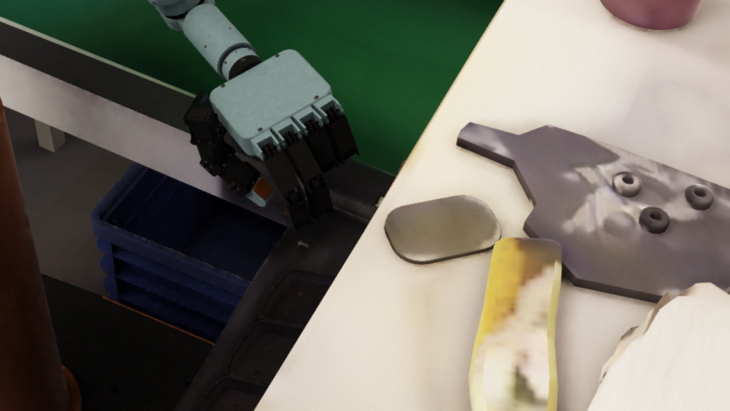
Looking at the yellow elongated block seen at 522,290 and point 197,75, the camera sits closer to the yellow elongated block seen at 522,290.
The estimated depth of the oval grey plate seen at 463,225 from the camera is 0.50 meters.
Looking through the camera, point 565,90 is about 0.58 meters away.
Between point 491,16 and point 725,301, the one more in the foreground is point 725,301.
